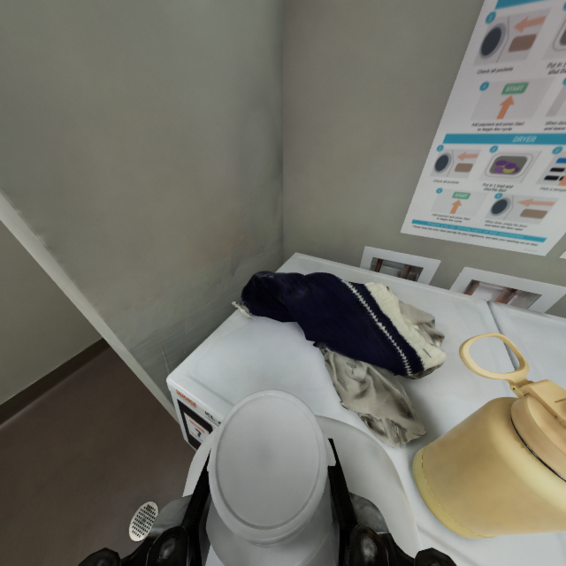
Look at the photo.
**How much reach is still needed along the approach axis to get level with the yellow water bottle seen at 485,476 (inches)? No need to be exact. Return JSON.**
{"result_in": 3}

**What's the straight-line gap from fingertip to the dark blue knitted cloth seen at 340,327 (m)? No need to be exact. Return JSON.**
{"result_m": 0.34}

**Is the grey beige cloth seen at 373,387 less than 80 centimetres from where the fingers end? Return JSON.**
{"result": true}

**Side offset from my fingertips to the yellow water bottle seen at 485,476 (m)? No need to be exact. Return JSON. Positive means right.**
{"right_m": 0.20}

